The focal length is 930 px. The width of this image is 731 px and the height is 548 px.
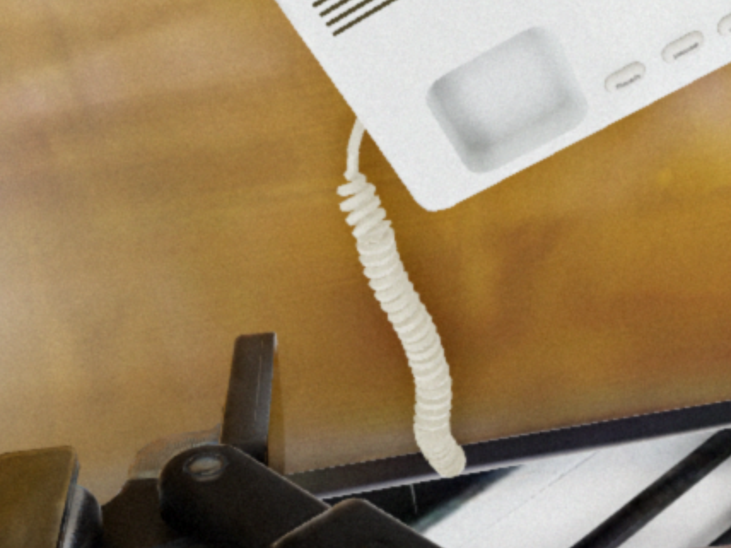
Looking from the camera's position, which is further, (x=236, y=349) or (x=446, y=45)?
(x=446, y=45)

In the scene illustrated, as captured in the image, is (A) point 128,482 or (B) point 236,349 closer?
(A) point 128,482

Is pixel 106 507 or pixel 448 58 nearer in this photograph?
pixel 106 507

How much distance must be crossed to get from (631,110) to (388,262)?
0.294 ft

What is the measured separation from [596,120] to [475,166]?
0.127 ft

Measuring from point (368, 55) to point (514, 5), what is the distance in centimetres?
4.2

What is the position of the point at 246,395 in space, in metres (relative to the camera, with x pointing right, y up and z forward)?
(-0.017, -0.017, 0.134)

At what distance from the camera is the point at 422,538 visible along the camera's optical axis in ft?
0.306

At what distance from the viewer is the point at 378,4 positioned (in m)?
0.245

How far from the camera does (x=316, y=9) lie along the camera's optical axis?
0.243 m

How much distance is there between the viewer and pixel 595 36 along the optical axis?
263 mm

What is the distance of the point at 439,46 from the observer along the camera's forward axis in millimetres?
256

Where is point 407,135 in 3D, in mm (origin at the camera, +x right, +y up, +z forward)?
(12, 41, 274)

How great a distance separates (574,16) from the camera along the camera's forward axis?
0.845 feet

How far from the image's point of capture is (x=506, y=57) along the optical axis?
0.273m

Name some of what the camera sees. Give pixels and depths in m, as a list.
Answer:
- coiled handset cord (432, 441): 0.348 m

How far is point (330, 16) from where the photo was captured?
0.245 m
